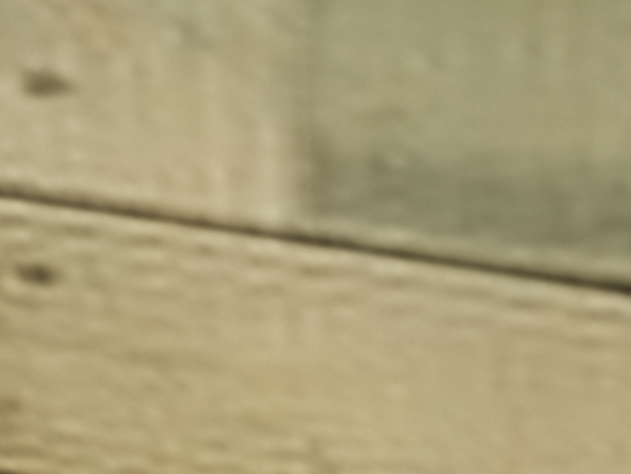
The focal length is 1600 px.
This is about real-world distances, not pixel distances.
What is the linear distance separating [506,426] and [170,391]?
0.05 metres

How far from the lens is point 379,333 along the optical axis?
20.2cm

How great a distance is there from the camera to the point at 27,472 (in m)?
0.24

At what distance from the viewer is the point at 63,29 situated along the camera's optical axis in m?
0.19

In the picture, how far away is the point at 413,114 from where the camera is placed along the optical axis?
0.18 m

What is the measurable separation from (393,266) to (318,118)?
0.070ft

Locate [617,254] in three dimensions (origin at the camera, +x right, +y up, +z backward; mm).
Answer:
(35, -2, -185)

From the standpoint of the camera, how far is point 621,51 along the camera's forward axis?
6.70 inches

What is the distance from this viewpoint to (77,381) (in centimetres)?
22.3

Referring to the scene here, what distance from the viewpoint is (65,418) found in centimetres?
22.8

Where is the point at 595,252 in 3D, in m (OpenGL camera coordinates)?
(0.032, -0.002, -0.185)

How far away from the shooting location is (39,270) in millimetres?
213

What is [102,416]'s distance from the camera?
0.741ft

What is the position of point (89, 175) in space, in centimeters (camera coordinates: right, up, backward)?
(-2.8, 0.8, -20.1)
